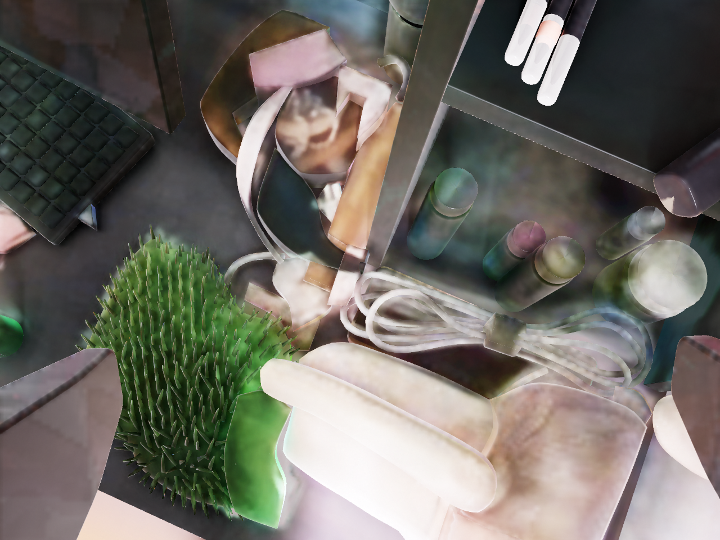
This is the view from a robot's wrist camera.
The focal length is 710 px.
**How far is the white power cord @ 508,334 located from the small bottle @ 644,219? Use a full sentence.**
The distance of the white power cord @ 508,334 from the small bottle @ 644,219 is about 14.0 centimeters.

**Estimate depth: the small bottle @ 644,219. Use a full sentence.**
Along the camera's viewing axis, the small bottle @ 644,219 is 55.8 centimeters out.

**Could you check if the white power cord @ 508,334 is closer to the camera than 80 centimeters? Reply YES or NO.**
YES

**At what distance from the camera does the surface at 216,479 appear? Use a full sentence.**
The range from the camera to the surface at 216,479 is 53.6 centimeters.

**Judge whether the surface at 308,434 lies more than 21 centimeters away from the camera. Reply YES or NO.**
YES

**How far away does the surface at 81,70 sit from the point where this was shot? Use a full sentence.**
In camera coordinates, the surface at 81,70 has a depth of 53.2 centimeters.

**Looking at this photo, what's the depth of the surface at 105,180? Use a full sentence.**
From where the picture was taken, the surface at 105,180 is about 60.7 centimeters away.

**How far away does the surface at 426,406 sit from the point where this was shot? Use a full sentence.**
The distance between the camera and the surface at 426,406 comes out to 51.6 centimeters.

